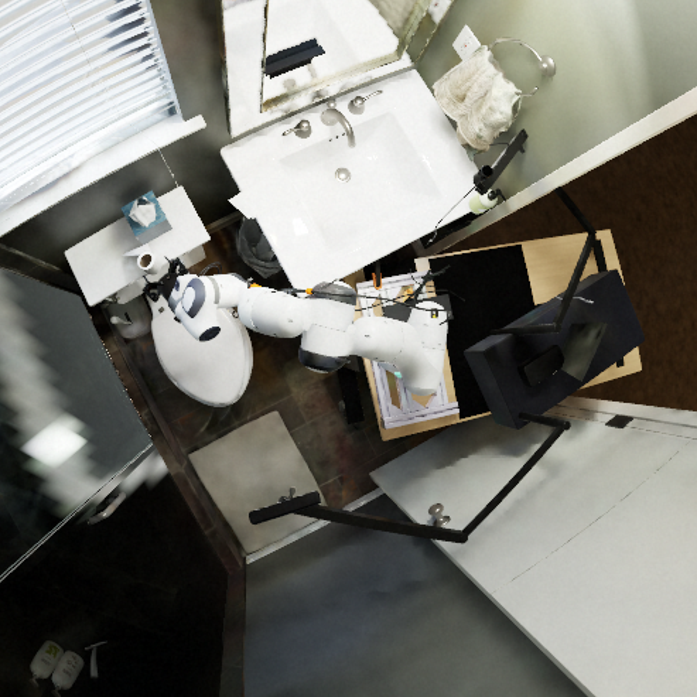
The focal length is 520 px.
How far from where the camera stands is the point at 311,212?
1739 mm

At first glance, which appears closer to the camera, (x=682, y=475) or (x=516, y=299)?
(x=682, y=475)

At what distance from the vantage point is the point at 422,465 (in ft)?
7.442

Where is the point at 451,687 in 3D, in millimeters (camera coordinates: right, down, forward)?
(259, 777, 1021)

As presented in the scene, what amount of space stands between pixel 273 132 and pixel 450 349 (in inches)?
37.65

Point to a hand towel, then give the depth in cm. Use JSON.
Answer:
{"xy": [467, 88], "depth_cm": 136.2}

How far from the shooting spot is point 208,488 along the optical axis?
7.807 feet

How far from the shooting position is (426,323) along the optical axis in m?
1.379

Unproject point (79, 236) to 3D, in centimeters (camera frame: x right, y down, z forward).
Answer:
(-90.4, -38.5, 158.3)

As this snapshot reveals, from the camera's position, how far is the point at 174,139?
4.073 ft

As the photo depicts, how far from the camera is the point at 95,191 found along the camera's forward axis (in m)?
1.339

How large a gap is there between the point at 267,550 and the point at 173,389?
2.970 feet

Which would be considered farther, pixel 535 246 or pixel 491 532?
pixel 535 246

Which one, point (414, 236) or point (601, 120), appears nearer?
point (601, 120)

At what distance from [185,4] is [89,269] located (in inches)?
40.72

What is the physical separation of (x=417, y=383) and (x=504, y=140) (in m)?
0.802

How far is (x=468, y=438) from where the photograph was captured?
2.297 m

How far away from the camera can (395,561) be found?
1.759 meters

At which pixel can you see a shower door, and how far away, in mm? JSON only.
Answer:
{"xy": [123, 670], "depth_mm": 910}
